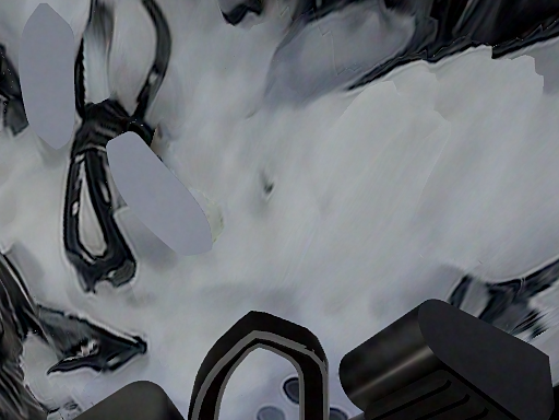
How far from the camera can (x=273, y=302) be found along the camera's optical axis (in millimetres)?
220

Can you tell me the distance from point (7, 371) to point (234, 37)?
30.5cm

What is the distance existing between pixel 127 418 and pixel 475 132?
4.22 inches

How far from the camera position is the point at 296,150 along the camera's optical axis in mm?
150

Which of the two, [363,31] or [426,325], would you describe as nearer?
[426,325]

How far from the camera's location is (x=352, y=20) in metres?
0.14

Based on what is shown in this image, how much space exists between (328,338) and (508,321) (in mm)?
71

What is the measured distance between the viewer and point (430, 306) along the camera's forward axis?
81 millimetres

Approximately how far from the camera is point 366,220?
16.0cm

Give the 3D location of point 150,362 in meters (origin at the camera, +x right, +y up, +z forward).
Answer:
(-0.069, -0.082, 0.248)

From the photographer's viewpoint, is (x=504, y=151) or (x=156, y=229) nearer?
(x=504, y=151)

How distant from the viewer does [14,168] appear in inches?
8.24

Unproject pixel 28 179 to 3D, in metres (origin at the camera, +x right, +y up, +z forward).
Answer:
(-0.112, 0.013, 0.209)

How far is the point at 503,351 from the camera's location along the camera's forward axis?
3.26 inches

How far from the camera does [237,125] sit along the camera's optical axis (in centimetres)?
17.1

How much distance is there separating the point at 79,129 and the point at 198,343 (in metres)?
0.11

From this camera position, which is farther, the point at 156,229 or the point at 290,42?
the point at 156,229

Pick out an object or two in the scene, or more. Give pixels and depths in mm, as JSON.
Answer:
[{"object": "flat light grey sheet", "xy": [145, 175], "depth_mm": 179}]
